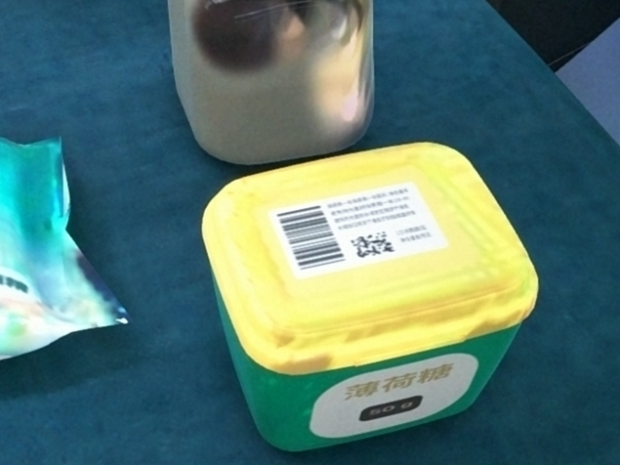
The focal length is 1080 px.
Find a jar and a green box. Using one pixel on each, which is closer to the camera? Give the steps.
Jar: at (237, 60), depth ≈ 39.8 cm
Green box: at (424, 297), depth ≈ 30.5 cm
Comparison: 30.5 < 39.8
Closer: green box
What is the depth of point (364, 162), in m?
0.34
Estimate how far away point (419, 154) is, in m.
0.34
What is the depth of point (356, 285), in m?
0.31
